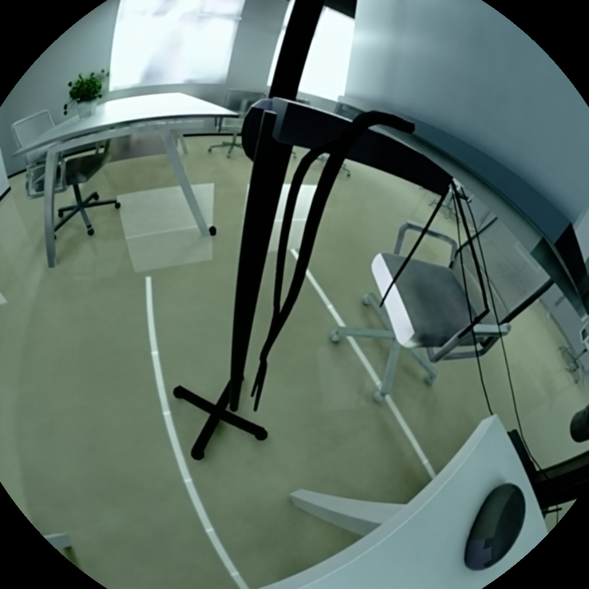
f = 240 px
Input: Ranking pixel column 371, row 512 and pixel column 347, row 328 by distance from the camera, which comes out farther?
Output: pixel column 347, row 328
Input: Ranking pixel column 488, row 299 and pixel column 354, row 527 by distance from the camera, which comes out farther?
Output: pixel column 488, row 299
Input: Ranking pixel column 436, row 271 and pixel column 422, row 67 by distance from the camera, which comes out farther?
Output: pixel column 436, row 271
